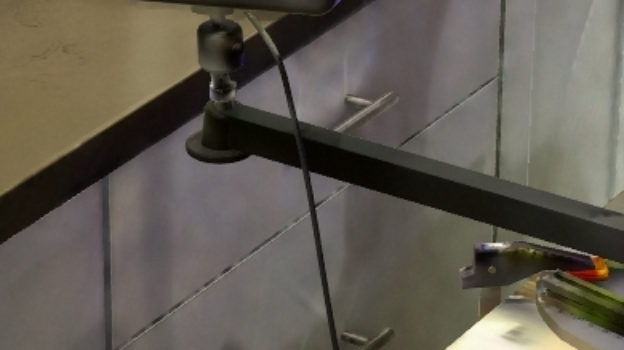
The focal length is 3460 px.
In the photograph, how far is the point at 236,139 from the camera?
7.505 ft

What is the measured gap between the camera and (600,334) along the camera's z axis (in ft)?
8.490

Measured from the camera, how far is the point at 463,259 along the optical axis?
3.205 meters

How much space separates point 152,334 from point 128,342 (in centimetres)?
3.3

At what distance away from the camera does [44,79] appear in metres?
2.684

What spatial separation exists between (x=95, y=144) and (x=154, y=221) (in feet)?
0.453

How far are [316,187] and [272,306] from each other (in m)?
0.107

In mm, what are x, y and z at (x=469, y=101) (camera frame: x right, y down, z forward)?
(143, -67, 3133)

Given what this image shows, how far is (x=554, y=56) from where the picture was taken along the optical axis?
129.05 inches

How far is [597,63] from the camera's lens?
3.363 m

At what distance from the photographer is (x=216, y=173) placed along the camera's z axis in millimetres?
2784

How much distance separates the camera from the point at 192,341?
2.820 meters

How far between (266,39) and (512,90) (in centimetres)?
99.5

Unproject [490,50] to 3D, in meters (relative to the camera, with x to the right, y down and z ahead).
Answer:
(0.162, -0.113, 3.141)

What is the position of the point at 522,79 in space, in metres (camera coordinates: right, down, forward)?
(0.196, -0.089, 3.217)

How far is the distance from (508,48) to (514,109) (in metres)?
0.071

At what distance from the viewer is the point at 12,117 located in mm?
2625
